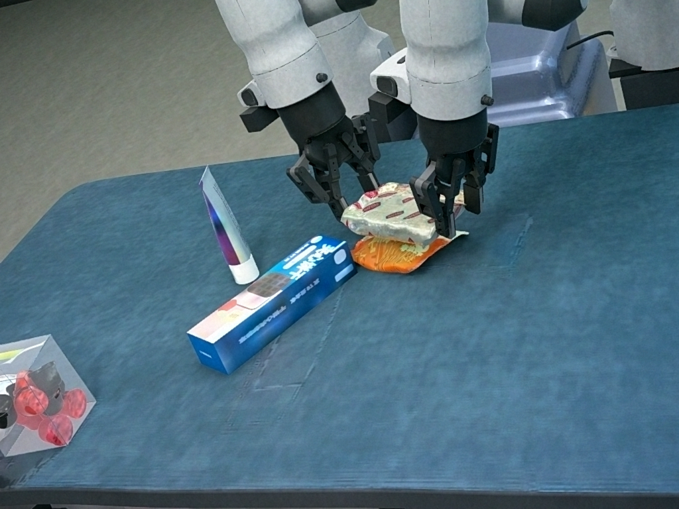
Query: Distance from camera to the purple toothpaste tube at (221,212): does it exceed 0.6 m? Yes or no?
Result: Yes.
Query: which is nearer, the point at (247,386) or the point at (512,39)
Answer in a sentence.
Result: Checking the point at (247,386) against the point at (512,39), the one with less depth is the point at (247,386).
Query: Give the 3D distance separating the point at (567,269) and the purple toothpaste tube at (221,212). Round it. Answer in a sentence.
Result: In the real scene, the point at (567,269) and the purple toothpaste tube at (221,212) are separated by 0.4 m, point to point.
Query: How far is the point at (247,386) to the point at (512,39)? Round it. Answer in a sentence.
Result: The distance from the point at (247,386) to the point at (512,39) is 0.8 m.
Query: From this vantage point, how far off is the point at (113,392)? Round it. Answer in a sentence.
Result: The camera sees the point at (113,392) at a depth of 1.4 m.
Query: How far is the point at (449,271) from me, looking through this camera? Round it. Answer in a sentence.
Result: The estimated depth of the point at (449,271) from the camera is 1.4 m.
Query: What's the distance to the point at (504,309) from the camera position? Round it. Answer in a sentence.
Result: The estimated depth of the point at (504,309) from the camera is 1.3 m.
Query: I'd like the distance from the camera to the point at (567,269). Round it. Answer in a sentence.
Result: From the look of it, the point at (567,269) is 1.3 m from the camera.
